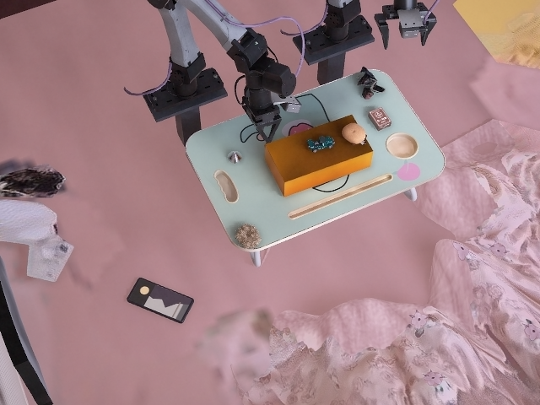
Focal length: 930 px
Query: Give me the range from the camera to the fuzzy brown ball at pixel (246, 233). I need it in m. No need to be exact. Number only.
Result: 2.3
Query: How far apart are the dark cloth at pixel (37, 181) and the phone at pixel (146, 291) in real space, point to point in m? No need to be exact. Number only.
Result: 0.5
Query: What is the depth value of the dark cloth at pixel (37, 181) in m? No need to be exact. Number only.
Result: 2.6
Query: what is distance of the orange box at pixel (294, 176) to the camera
I need it in m. No need to be exact. Number only.
Result: 2.3
Query: How far back from the lens is the phone at pixel (146, 291) in m? No need to be exact. Number only.
Result: 2.4
